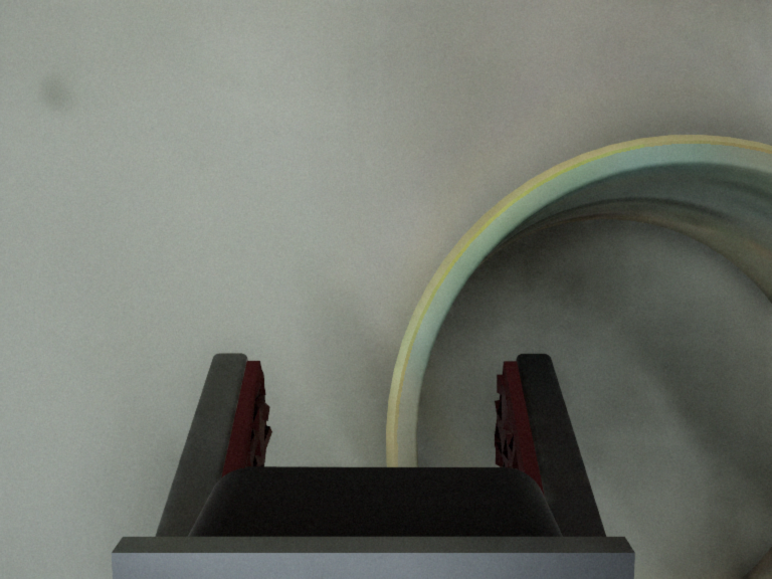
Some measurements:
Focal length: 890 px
Q1. Euclidean distance, fingertips → the spot at pixel (752, 350), in cm?
A1. 8.9 cm

Q2. How far must the jaws travel forward to reach the level of the spot at pixel (511, 131), in cm?
A2. 6.7 cm

Q3. Could you tell me how far to the left or right the spot at pixel (417, 246) is from the fingers, in cm?
A3. 0.7 cm to the right

Q4. how much further does the gripper need to advance to be level with the spot at pixel (417, 246)
Report lengths in cm.
A4. 5.2 cm

Q5. Is the spot at pixel (511, 131) left or right of the robot hand?
A5. right

